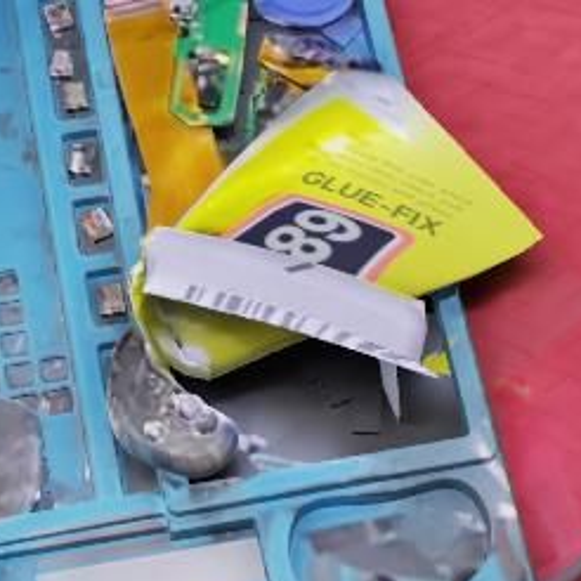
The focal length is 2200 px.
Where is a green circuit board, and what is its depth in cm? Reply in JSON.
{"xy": [211, 62], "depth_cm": 52.1}
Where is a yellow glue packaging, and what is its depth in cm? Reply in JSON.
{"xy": [353, 197], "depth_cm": 49.6}
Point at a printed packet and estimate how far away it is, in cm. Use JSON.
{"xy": [346, 301], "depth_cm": 48.0}
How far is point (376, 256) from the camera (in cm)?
49.0
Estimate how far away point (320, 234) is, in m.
0.489
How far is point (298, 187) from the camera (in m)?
0.495
